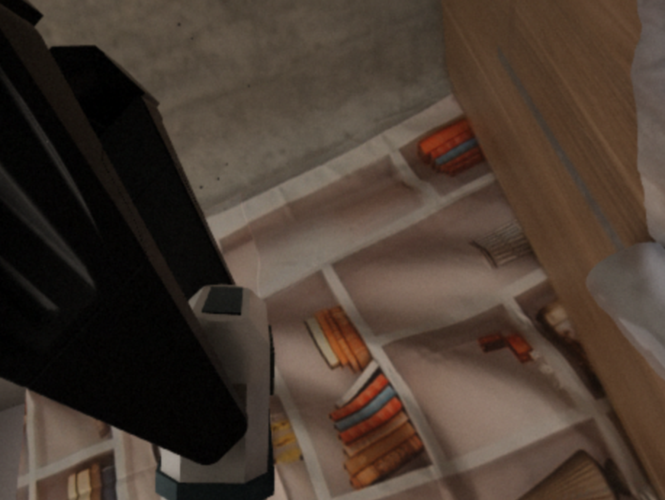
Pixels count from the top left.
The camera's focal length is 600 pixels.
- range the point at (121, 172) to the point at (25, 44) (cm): 8.7
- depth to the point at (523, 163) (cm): 79.7
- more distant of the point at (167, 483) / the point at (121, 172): point at (121, 172)
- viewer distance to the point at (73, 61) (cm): 17.1
